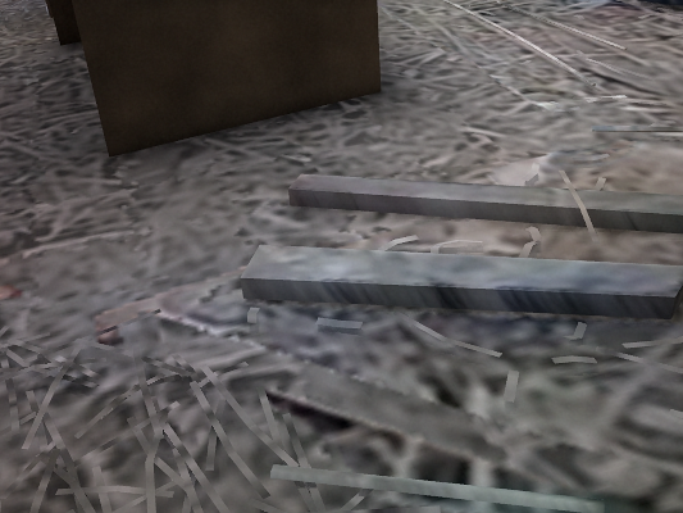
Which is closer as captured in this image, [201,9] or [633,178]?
[633,178]

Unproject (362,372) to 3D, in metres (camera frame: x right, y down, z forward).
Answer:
(0.008, 0.047, 0.331)

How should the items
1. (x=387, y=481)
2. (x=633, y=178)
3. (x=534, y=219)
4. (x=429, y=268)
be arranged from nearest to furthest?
(x=387, y=481) < (x=429, y=268) < (x=534, y=219) < (x=633, y=178)

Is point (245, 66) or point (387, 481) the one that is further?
point (245, 66)

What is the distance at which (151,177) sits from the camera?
492mm

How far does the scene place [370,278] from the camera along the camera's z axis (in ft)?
1.198

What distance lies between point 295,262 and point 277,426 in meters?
0.094

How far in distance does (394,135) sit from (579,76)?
0.147 metres

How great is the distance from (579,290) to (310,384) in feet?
0.394

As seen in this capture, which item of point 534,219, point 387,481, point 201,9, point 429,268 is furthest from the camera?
point 201,9

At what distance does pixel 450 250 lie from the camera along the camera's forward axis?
1.321 ft

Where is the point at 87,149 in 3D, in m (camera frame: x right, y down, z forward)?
(-0.164, -0.069, 0.533)

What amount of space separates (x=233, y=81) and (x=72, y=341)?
0.779ft

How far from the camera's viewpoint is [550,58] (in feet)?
2.021

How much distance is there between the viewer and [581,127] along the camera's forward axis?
511mm

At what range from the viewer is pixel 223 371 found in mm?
329

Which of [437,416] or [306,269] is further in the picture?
[306,269]

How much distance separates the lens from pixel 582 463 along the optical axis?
0.283 meters

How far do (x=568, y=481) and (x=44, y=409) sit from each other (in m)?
0.192

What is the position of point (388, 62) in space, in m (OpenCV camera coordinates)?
(0.036, -0.149, 0.632)

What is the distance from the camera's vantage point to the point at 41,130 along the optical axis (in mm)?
565

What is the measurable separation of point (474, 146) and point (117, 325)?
245mm

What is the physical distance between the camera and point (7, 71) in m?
0.675
